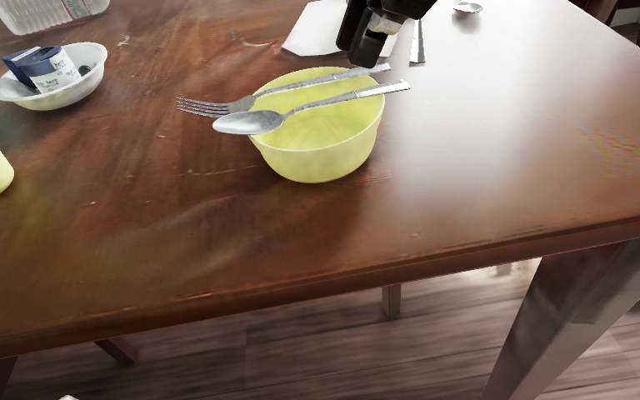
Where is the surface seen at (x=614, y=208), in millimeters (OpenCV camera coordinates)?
(204, 6, 265)

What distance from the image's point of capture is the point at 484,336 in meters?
0.958

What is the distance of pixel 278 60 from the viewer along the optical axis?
0.483 meters

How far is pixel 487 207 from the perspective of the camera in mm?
281

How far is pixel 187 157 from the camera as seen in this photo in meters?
0.373

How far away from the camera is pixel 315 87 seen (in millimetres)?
365

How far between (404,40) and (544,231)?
0.308 metres

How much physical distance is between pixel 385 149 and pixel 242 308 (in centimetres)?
18.0

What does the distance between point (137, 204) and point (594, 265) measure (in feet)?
1.431

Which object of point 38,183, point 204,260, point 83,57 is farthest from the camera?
point 83,57

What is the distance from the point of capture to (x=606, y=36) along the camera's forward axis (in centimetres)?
41.5

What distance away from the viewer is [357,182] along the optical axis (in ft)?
1.039

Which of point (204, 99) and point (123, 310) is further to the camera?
point (204, 99)

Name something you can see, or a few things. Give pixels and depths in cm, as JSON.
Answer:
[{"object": "silver spoon", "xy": [270, 118], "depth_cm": 31.2}, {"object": "silver utensil", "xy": [417, 39], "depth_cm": 46.0}, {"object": "silver fork", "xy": [249, 102], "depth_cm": 32.4}, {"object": "white bowl", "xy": [47, 102], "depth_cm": 44.7}]

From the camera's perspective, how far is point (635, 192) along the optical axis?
10.69 inches

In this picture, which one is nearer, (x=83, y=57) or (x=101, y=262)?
(x=101, y=262)

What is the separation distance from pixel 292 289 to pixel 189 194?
0.136 metres

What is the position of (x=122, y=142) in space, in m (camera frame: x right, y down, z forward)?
(-0.209, -0.060, 0.405)
